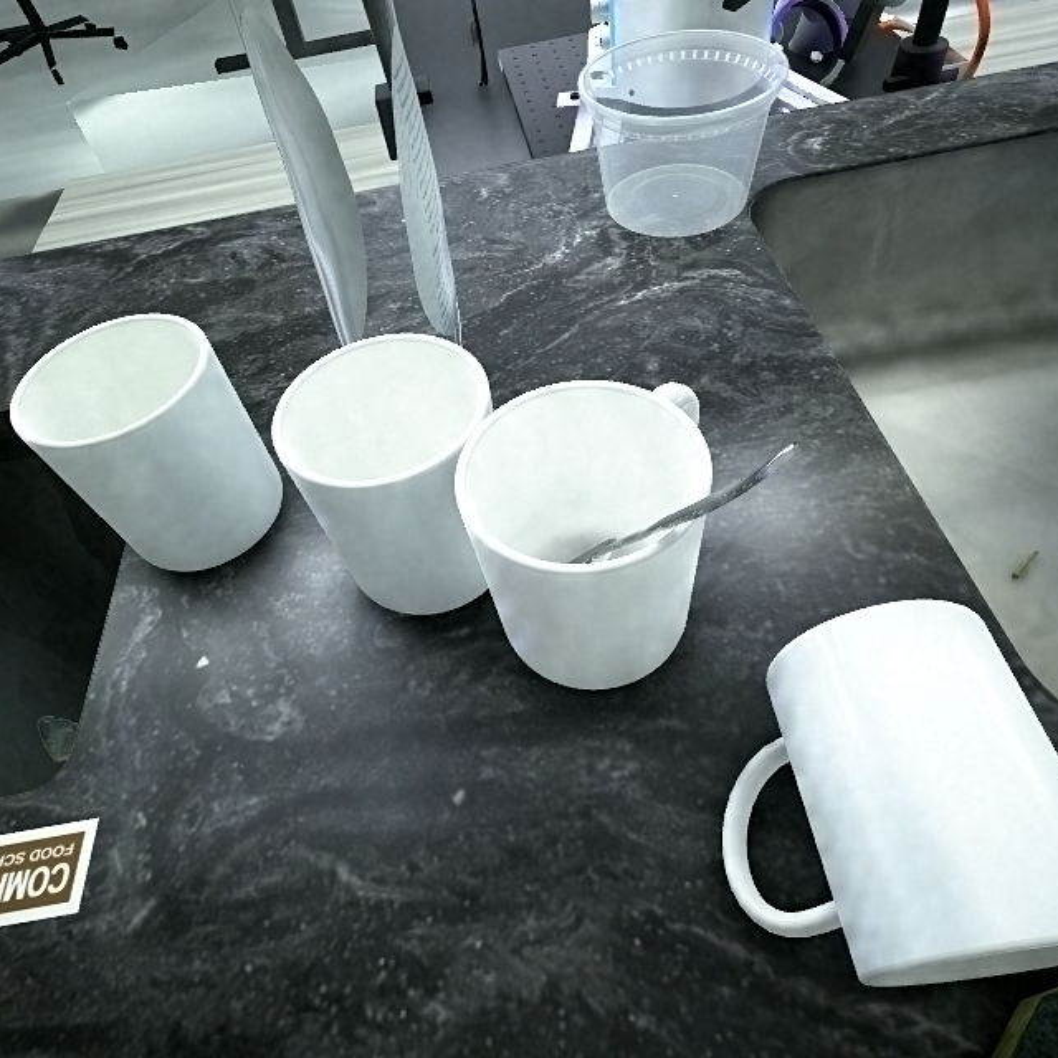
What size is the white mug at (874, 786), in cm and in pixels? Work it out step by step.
Physical size: about 10.7 cm
Opposite edges: (793, 640), (980, 976)
Size in pixels = sqrt((980 - 793)^2 + (976 - 640)^2) = 385 px
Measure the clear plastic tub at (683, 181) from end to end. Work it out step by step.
Physical size: about 12.9 cm
Opposite edges: (682, 29), (682, 236)
Size in pixels = 236 - 29 = 207 px
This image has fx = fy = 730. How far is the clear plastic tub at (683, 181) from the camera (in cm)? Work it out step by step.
Depth = focal length * physical size / size in pixels = 730 * 12.9 / 207 = 45.5 cm
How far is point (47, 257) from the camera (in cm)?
53.2
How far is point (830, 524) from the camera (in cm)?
31.0
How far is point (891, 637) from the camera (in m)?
0.204
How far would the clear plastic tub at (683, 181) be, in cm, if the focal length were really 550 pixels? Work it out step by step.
Depth = focal length * physical size / size in pixels = 550 * 12.9 / 207 = 34.3 cm
